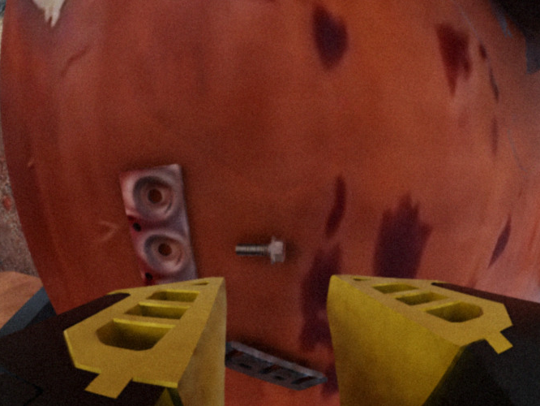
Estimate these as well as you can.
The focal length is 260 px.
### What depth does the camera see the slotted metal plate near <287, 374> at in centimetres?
About 13.7 centimeters

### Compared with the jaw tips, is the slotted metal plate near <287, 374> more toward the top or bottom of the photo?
Bottom

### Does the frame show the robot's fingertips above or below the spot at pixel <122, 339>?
Above

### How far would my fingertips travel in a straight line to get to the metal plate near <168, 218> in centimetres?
About 5.7 centimeters

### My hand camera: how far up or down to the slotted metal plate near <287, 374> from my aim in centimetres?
8.8 centimeters down

